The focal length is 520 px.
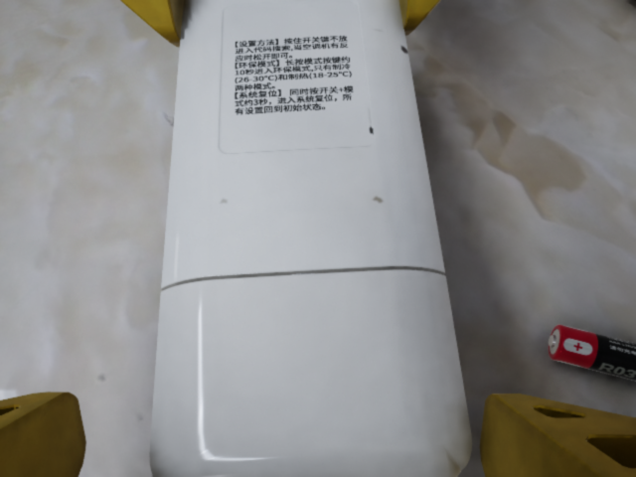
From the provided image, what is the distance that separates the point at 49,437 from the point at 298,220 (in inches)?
2.10

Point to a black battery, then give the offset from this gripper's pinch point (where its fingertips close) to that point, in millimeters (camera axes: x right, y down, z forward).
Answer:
[603,351], offset (82, -2, 49)

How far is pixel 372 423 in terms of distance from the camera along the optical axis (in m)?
0.082

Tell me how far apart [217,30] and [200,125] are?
0.086ft

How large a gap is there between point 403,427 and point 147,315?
3.79 inches

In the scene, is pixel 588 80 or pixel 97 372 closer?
pixel 97 372

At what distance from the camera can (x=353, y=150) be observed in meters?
0.103

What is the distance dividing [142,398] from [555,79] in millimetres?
182

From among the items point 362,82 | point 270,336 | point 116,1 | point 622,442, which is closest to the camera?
point 622,442

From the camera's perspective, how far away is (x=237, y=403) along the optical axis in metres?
0.084

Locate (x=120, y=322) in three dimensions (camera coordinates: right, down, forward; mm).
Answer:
(-58, 25, 152)

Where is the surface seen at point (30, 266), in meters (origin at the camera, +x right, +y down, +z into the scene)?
(-0.090, 0.009, 0.161)

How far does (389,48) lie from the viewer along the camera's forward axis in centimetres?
11.6

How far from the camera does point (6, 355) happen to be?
148mm

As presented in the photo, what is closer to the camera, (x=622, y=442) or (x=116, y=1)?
(x=622, y=442)

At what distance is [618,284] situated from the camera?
0.157m

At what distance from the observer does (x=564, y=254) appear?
16.2cm

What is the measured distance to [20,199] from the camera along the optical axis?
173 mm
